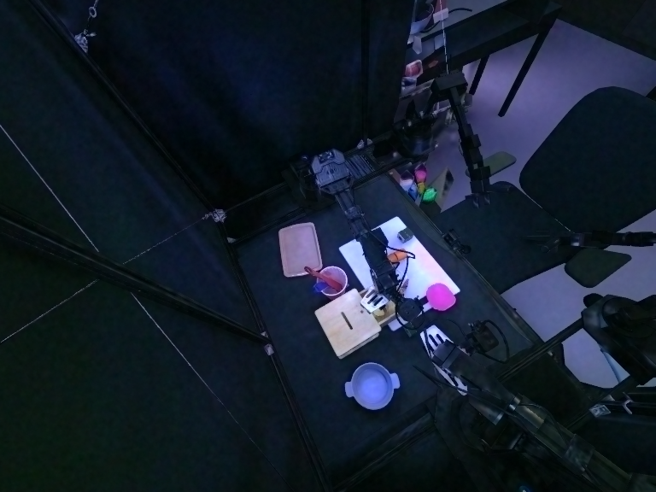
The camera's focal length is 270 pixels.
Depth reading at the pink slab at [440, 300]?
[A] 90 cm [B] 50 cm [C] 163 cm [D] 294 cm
A
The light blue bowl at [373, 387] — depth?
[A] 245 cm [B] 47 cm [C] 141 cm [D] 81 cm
D
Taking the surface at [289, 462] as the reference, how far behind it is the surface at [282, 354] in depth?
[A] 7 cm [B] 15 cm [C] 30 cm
C
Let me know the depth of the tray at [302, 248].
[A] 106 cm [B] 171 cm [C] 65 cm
A
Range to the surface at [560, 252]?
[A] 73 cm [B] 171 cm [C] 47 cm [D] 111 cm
D
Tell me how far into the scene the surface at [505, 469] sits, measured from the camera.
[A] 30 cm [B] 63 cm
B
